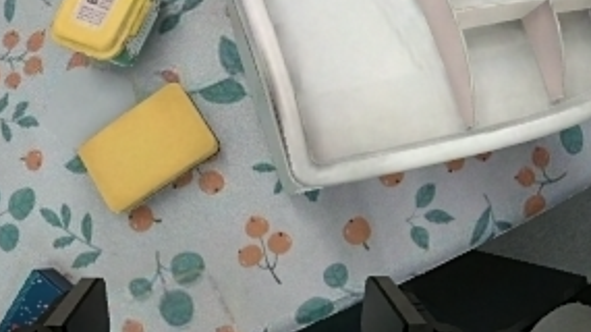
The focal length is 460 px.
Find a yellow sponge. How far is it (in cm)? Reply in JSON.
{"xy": [144, 140], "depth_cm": 38.3}
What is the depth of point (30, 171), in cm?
42.4
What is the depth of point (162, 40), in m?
0.406
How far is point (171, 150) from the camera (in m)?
0.382
